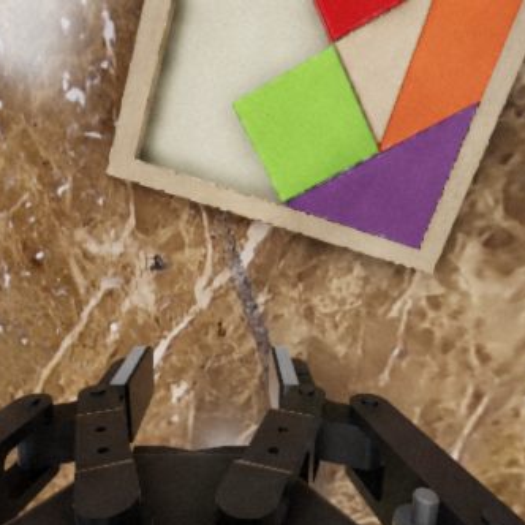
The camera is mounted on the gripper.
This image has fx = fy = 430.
In my own camera frame, to point at the spot at pixel (441, 78) I have to go up.
For the fingertips to be even with the spot at pixel (441, 78), the arm must advance 35 millimetres.
In the gripper's forward direction, the gap from the tips to the spot at pixel (489, 37) measures 35 millimetres.
The range from the camera to the spot at pixel (16, 283) is 217 millimetres.
To aim the arm at the spot at pixel (489, 37), jog it 116 millimetres to the right and 135 millimetres up.
